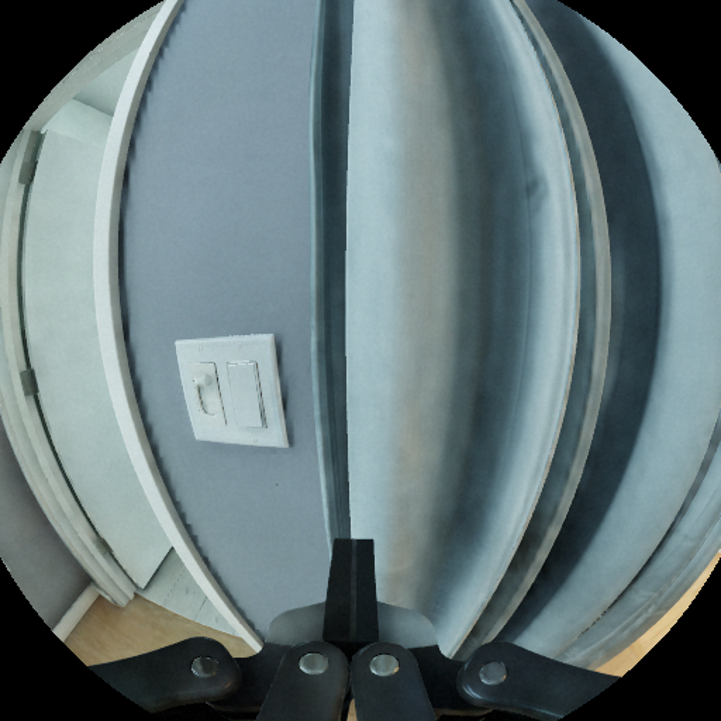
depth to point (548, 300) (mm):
100
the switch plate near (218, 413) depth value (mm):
258
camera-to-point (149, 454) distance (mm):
287
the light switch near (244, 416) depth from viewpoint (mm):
255
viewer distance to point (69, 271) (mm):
627
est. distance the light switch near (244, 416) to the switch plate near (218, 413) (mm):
31
